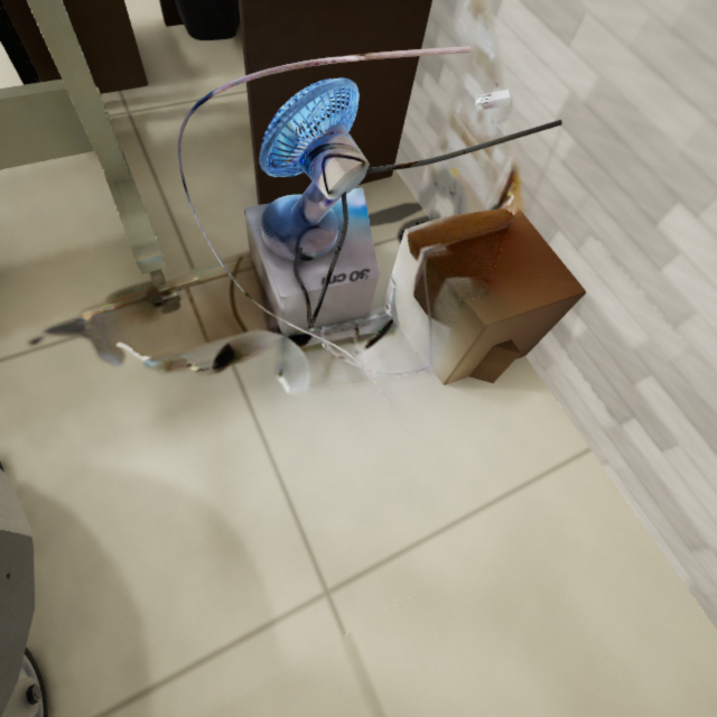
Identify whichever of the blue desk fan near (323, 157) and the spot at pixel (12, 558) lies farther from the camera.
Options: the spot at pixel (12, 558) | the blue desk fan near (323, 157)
the blue desk fan near (323, 157)
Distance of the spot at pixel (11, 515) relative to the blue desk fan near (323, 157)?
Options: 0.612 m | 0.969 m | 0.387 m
0.612 m
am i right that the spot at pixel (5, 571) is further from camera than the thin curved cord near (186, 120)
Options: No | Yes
No
